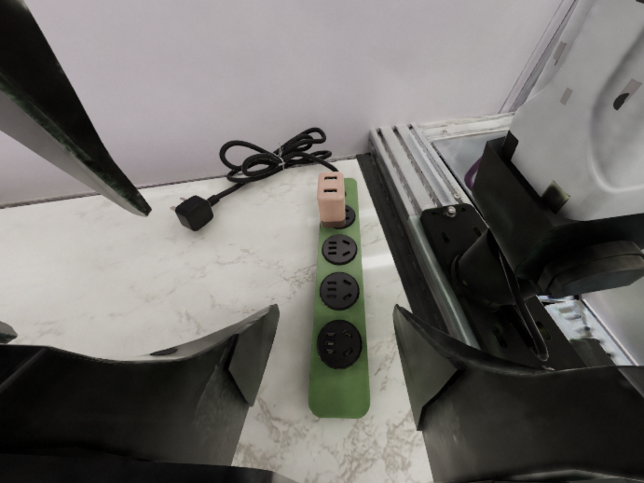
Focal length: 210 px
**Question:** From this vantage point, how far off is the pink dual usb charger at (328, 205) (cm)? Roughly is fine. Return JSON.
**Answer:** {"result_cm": 20}

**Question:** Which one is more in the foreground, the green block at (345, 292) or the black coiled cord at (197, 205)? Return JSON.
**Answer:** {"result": "green block"}

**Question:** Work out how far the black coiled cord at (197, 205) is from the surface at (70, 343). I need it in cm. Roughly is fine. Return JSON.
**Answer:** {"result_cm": 18}

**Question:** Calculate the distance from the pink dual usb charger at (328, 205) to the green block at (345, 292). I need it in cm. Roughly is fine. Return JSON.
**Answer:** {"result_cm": 8}

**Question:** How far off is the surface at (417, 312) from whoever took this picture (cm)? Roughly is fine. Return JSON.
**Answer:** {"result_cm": 21}

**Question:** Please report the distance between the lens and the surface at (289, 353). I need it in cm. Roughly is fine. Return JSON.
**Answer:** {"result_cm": 20}

